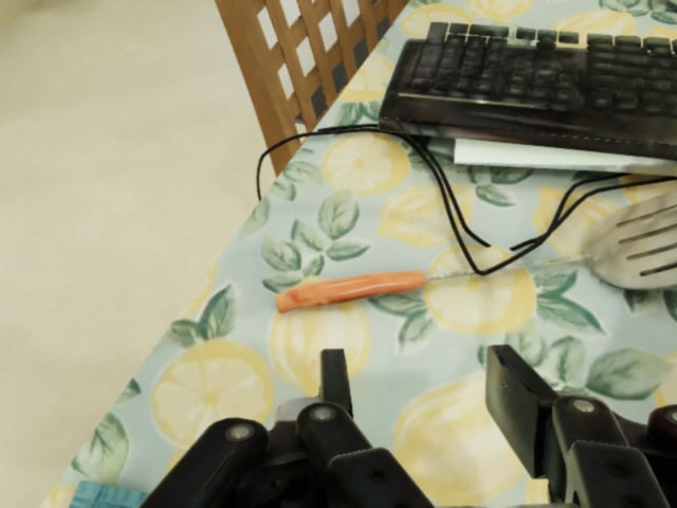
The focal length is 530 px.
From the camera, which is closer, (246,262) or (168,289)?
(246,262)

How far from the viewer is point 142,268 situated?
135.4 cm

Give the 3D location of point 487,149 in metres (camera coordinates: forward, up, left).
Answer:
(0.433, 0.084, -0.119)

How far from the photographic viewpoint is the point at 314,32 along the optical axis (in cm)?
63.7

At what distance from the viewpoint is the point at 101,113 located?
69.02 inches

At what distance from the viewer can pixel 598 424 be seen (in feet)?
0.382

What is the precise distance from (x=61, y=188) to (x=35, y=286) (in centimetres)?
35.1

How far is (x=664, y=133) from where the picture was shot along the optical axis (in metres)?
0.410

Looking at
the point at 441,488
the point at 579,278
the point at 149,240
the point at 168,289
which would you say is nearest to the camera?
the point at 441,488

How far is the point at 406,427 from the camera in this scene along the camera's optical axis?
32.3 cm

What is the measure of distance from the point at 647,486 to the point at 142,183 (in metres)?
1.600

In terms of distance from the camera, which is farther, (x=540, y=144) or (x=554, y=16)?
(x=554, y=16)

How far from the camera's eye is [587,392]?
331 mm

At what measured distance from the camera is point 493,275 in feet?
1.261

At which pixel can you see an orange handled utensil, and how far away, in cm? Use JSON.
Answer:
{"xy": [622, 272], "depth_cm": 37.1}

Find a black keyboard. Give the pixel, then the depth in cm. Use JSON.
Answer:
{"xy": [676, 101], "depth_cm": 43.1}

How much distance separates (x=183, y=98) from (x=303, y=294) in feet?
5.209

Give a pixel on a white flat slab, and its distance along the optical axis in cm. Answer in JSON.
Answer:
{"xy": [495, 157], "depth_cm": 42.8}

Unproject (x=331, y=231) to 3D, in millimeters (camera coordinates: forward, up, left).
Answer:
(417, 18, 6)

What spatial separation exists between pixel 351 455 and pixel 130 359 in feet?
3.997
